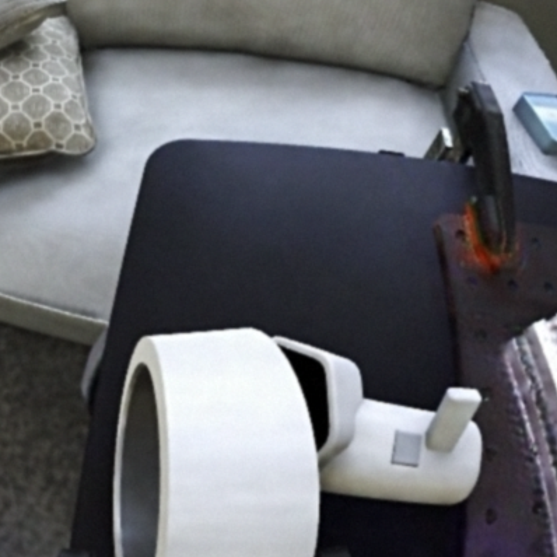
Please tell me the depth of the white vr controller at (233,526) as seen from the camera. (in centimetres) Roughly 6.9 cm.
does point (164,508) exceed 5 cm in distance from the camera
Reply YES or NO. YES.
If you stretched a string from point (413,69) straight to the black clamp at (491,214), how long would it be? (in centimetres) ~78.4 cm
Is the black clamp at (491,214) or point (459,406) the nearer one? That's point (459,406).
For this image, is point (351,58) less than 100 cm away from the camera? Reply YES or NO. YES.
